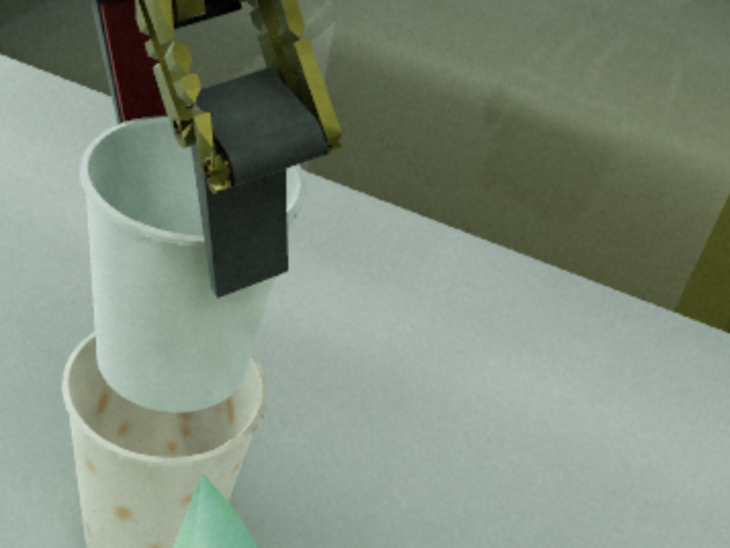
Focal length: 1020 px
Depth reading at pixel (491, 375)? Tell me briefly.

Close to 551 mm.

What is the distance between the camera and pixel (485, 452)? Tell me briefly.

About 507 mm from the camera.

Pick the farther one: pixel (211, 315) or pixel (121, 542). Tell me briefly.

That's pixel (121, 542).

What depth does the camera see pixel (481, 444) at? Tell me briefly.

Its depth is about 511 mm.

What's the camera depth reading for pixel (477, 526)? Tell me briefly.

It's 471 mm away.

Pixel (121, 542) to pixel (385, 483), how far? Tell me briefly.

Close to 135 mm.

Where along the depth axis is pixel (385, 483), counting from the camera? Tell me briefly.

Close to 479 mm.

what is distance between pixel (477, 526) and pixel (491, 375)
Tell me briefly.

Around 101 mm, point to point.

